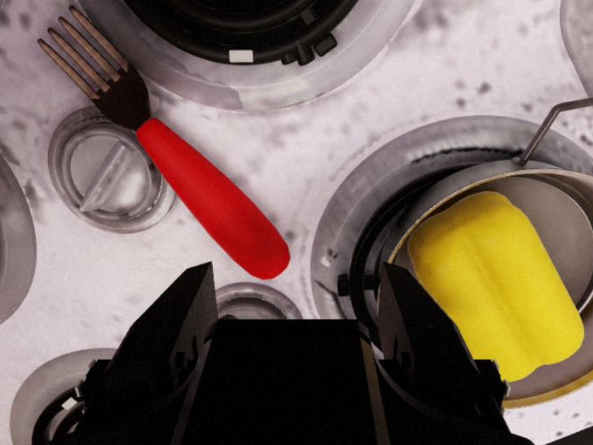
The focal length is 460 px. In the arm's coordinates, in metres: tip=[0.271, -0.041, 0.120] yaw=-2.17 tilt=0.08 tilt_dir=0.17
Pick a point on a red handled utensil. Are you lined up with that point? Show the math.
Red handled utensil: at (186, 169)
Going straight down, the gripper lands at: (307, 234)
Error right in the picture ≈ -0.047 m
Error up in the picture ≈ 0.031 m
Picture right, in the arm's axes = (cos(yaw), sin(yaw)) = (cos(-2.17), sin(-2.17)) = (-0.564, -0.826)
Picture up, in the arm's axes = (-sin(yaw), cos(yaw)) = (0.826, -0.564)
Move = error right * picture right + error up * picture up = -0.047 * (-0.564, -0.826) + 0.031 * (0.826, -0.564) = (0.052, 0.021) m
Goal = tip + move = (0.271, -0.041) + (0.052, 0.021) = (0.323, -0.020) m
Distance to move = sqrt(0.052^2 + 0.021^2) = 0.056 m
Lined up (within 0.02 m)? 0.056 >= 0.02, so no
